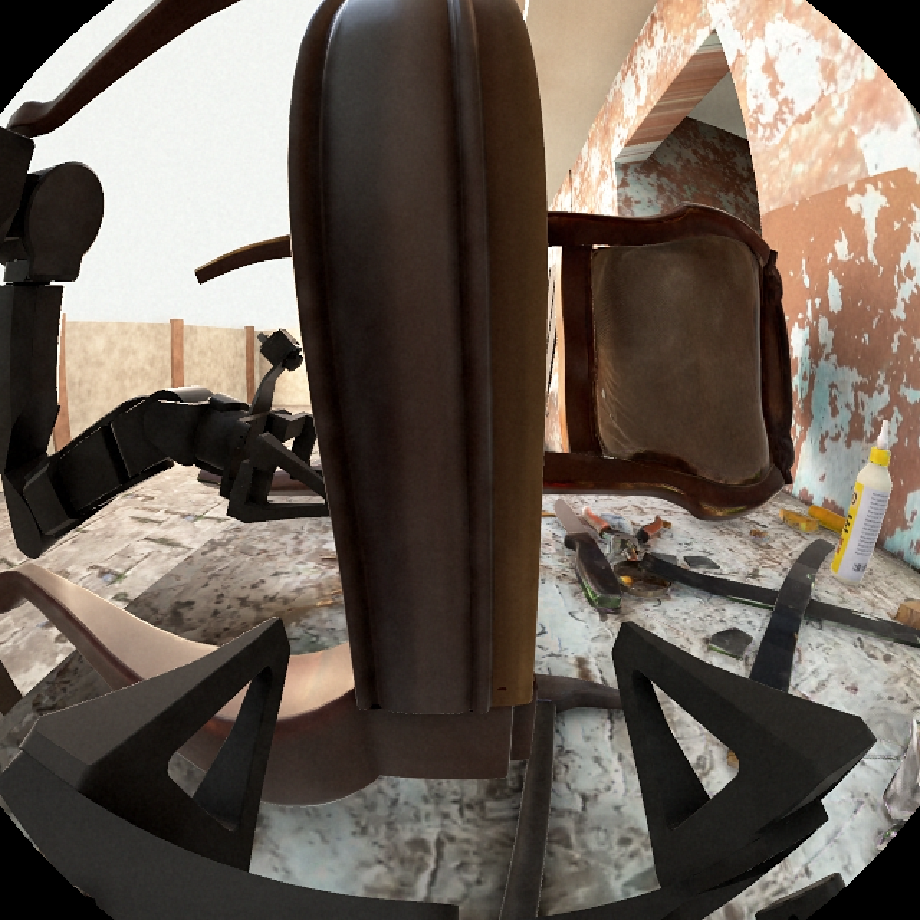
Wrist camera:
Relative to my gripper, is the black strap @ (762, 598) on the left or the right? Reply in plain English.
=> Right!
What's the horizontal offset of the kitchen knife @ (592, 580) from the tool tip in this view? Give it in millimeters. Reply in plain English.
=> Something like 139 mm right.
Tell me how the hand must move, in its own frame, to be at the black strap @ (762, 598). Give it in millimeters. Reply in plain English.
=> It's 327 mm right, 161 mm down and 160 mm forward.
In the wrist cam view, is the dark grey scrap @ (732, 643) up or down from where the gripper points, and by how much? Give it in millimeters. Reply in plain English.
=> 155 mm down in the tool frame.
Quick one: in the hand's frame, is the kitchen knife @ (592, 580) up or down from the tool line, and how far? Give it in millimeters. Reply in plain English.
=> For the arm to point straight at the kitchen knife @ (592, 580), its up/down shift in the gripper's frame is 151 mm down.
